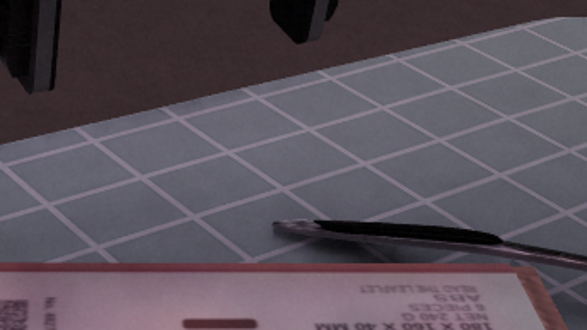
Q: What distance separates point [290, 267] from the camera? In millimetres, please.
A: 463
Q: How far apart are point [570, 130] and point [41, 305] in real space, point to point? In millimetres, please.
A: 336
Q: Which sits closer to the camera, point [360, 284] or point [330, 151], in this frame?
A: point [360, 284]
Q: quick q: point [403, 265] farther from cam than point [550, 60]?
A: nope
